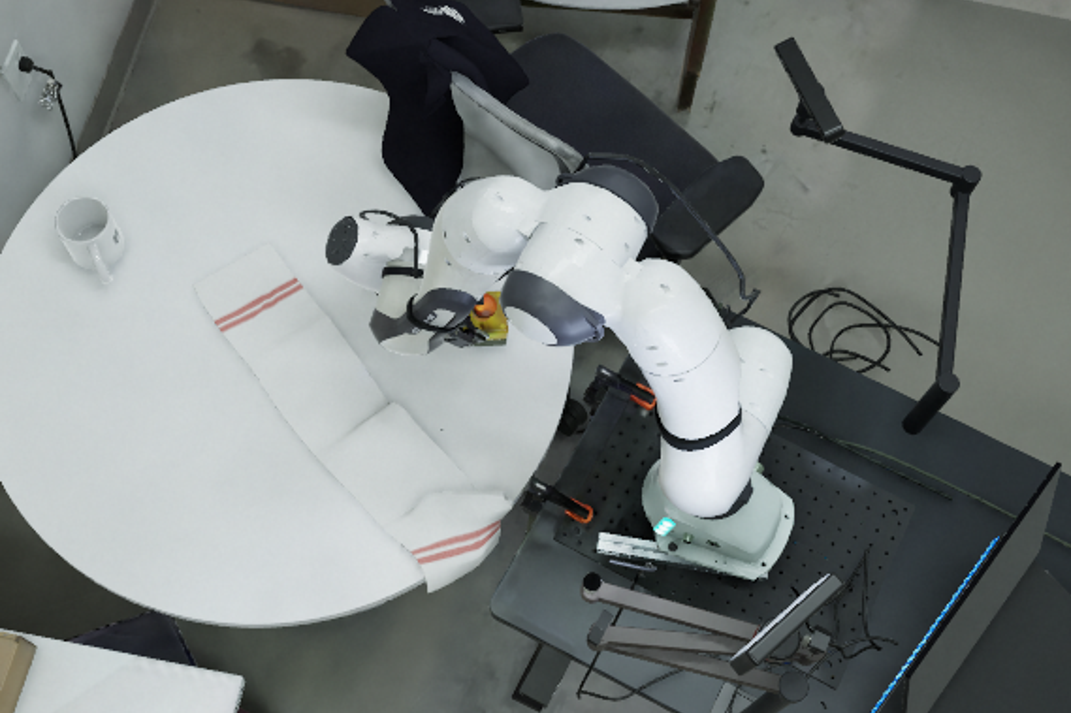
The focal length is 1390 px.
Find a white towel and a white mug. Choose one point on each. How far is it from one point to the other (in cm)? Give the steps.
White towel: at (373, 439), depth ≈ 207.5 cm
White mug: at (76, 230), depth ≈ 217.3 cm
Difference in the image plane ≈ 57.7 cm
Depth difference = 217.3 − 207.5 = 9.8 cm
Total distance = √(difference in the image plane² + depth difference²) = √(57.7² + 9.8²) = 58.5 cm
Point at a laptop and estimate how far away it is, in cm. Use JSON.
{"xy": [966, 687], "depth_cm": 188.8}
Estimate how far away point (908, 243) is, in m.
3.160
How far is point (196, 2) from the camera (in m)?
3.272
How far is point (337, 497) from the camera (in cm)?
205.0
